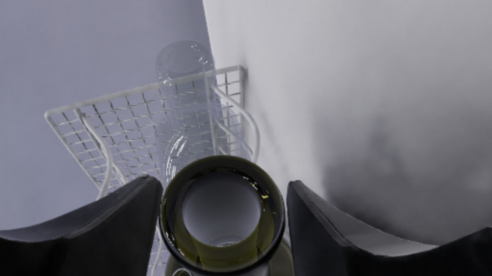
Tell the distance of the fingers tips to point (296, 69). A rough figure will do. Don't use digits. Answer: Six centimetres
